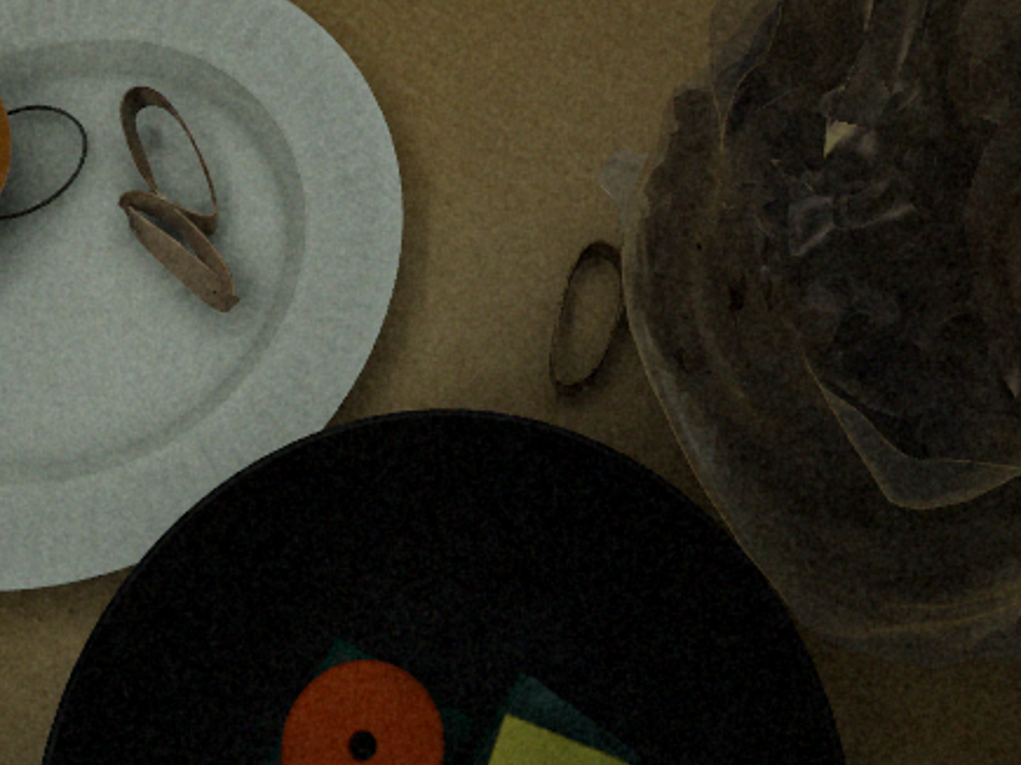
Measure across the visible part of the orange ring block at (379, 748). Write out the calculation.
Physical span: about 3.8 cm
Edges: (282, 748), (443, 748)
Span in the image = 443 - 282 = 161 px
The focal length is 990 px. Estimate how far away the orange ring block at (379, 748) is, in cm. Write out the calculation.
Depth = focal length * physical span / span in the image = 990 * 3.8 / 161 = 23.4 cm
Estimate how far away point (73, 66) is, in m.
0.359
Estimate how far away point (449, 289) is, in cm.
32.9
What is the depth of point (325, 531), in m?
0.269
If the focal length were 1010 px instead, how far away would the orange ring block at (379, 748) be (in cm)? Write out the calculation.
Depth = focal length * physical span / span in the image = 1010 * 3.8 / 161 = 23.8 cm
